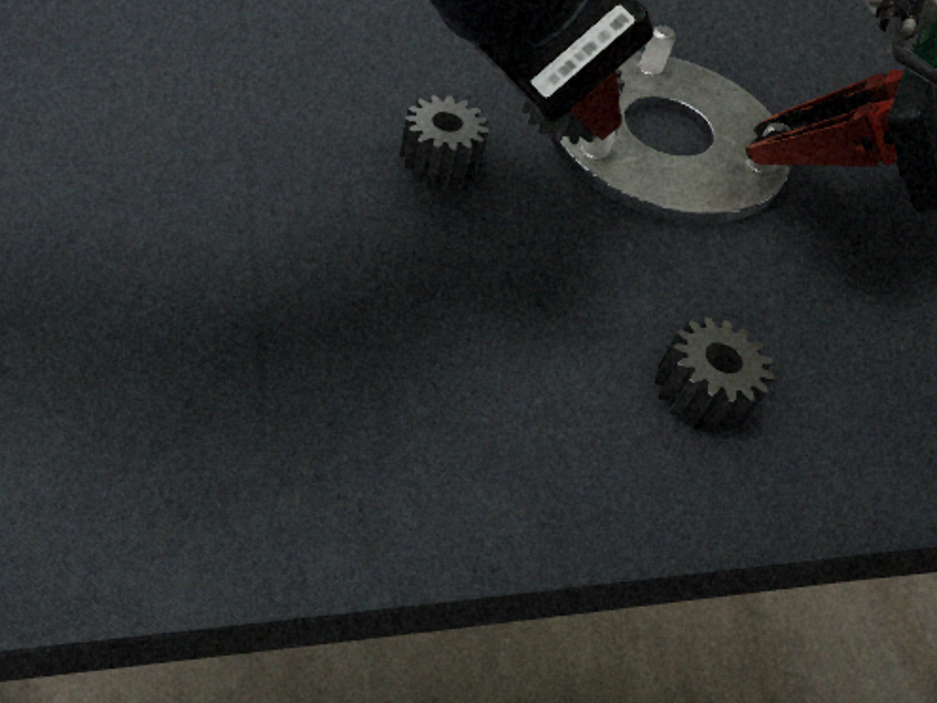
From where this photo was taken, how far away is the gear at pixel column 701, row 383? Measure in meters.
0.359
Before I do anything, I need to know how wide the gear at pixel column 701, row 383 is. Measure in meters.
0.042
